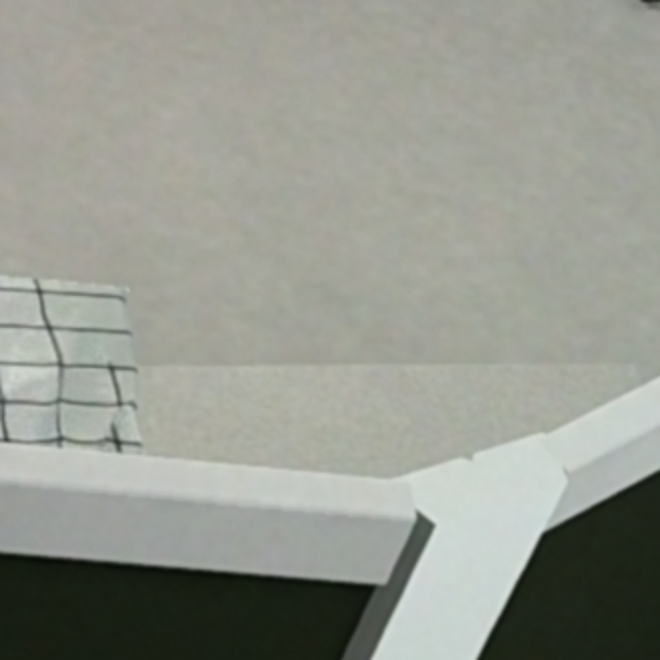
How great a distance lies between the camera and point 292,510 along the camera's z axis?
2.679 feet

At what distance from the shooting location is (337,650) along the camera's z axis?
0.872m

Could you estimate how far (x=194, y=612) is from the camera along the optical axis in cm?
85.2

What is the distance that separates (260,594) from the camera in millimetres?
849

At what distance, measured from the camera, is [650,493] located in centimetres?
93.2

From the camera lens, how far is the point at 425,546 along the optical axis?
83.3 cm

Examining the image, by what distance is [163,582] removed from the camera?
0.840m

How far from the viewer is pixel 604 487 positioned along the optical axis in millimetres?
885

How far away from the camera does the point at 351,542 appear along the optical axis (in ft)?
2.722
